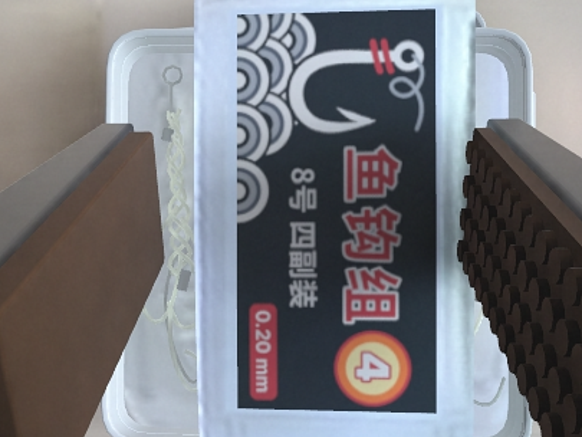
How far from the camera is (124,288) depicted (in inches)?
3.19

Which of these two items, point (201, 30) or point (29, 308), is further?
point (201, 30)

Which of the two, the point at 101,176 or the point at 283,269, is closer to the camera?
the point at 101,176

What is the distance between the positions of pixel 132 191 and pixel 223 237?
0.94 inches

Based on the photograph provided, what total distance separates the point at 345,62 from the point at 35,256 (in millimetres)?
64

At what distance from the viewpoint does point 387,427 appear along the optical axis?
10.4cm

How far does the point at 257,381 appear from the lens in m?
0.106

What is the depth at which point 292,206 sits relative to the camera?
0.106 meters

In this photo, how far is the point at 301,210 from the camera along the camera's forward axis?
0.347 feet

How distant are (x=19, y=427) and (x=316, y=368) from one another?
0.059 meters

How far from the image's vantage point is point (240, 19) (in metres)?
0.108

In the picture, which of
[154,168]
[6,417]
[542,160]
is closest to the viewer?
[6,417]

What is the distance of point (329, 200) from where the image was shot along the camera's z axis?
0.346ft

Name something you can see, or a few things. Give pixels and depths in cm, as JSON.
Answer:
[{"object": "label card", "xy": [381, 293], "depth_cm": 10.4}]

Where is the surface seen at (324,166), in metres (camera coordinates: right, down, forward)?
(0.005, -0.008, 0.106)

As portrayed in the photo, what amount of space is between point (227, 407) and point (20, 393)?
0.058m

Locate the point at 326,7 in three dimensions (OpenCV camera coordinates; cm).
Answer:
(0.5, -3.2, 10.8)

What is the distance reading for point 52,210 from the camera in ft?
0.219
